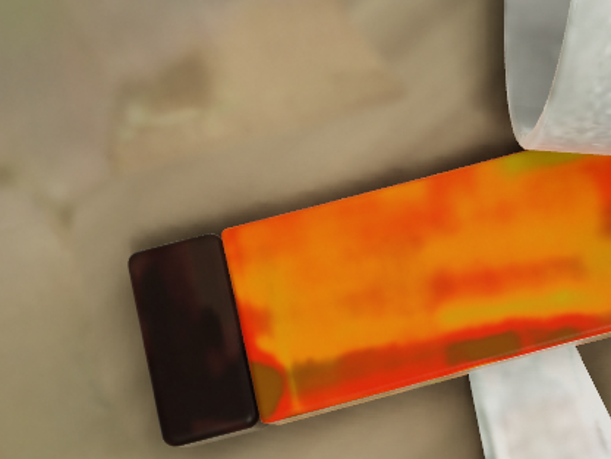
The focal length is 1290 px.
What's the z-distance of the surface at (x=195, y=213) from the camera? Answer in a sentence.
Relative to the camera, the surface at (x=195, y=213) sits at a depth of 313 mm.
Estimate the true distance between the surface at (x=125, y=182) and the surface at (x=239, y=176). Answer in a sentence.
Taking depth into account, the surface at (x=125, y=182) and the surface at (x=239, y=176) are 28 mm apart.
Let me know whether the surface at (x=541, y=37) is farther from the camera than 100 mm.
Yes
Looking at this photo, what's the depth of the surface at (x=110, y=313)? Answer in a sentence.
Relative to the camera, the surface at (x=110, y=313) sits at a depth of 313 mm.
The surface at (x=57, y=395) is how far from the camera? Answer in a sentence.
The surface at (x=57, y=395) is at a depth of 312 mm.
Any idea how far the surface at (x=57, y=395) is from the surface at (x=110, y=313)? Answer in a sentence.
The surface at (x=57, y=395) and the surface at (x=110, y=313) sit about 22 mm from each other.
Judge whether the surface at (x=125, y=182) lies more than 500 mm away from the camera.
No
